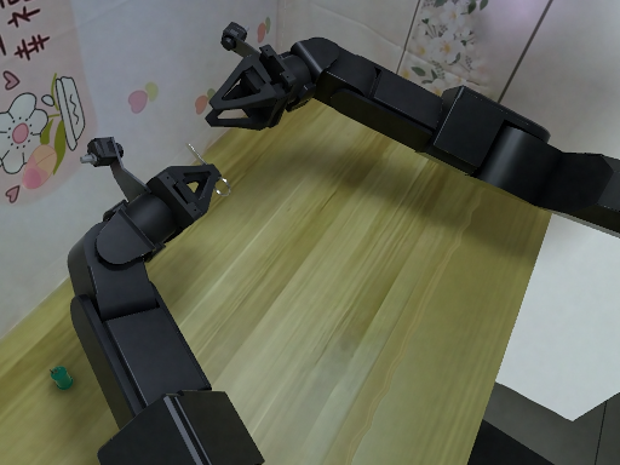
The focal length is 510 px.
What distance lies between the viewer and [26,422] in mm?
612

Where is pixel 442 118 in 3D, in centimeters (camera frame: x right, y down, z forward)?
(18.7, -16.2, 72.2)

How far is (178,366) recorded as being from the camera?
0.48 m

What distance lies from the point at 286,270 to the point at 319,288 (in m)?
0.06

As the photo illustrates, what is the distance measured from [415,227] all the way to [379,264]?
111 millimetres

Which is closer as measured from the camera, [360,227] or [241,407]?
[241,407]

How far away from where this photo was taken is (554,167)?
2.386 feet

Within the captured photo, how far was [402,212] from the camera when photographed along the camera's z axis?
89.9cm

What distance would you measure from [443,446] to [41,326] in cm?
55.5

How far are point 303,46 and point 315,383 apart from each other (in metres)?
0.45

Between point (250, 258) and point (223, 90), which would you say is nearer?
point (223, 90)

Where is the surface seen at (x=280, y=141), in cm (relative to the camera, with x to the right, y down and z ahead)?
(-5.6, -17.4, 97.1)

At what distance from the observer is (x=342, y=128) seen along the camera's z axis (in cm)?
101.5

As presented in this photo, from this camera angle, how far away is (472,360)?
0.74 metres

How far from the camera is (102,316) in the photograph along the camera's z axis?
0.49 m

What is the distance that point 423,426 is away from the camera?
2.204ft

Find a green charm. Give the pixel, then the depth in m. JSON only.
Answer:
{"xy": [62, 378], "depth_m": 0.618}

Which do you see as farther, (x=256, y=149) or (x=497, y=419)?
(x=497, y=419)
